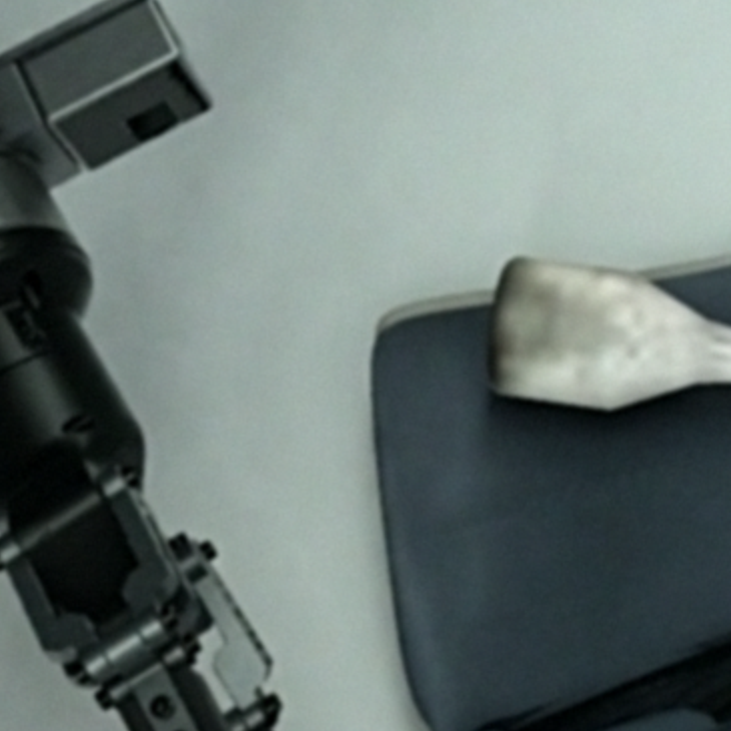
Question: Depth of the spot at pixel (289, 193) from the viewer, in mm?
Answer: 1017 millimeters

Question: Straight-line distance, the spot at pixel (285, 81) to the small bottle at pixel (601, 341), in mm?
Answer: 207 millimeters

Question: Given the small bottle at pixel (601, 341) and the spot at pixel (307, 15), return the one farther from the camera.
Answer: The spot at pixel (307, 15)

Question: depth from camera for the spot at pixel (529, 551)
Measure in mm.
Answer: 898 millimeters

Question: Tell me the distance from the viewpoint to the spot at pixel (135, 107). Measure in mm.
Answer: 816 millimeters

